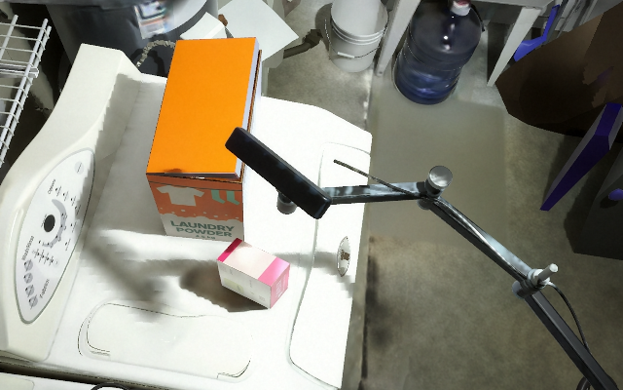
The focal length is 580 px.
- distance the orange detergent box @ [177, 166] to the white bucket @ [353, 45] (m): 1.61
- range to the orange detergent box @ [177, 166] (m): 0.94
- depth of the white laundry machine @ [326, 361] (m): 1.16
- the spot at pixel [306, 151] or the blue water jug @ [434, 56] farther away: blue water jug @ [434, 56]
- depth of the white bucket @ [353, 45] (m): 2.39
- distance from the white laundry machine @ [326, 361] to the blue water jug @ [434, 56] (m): 1.45
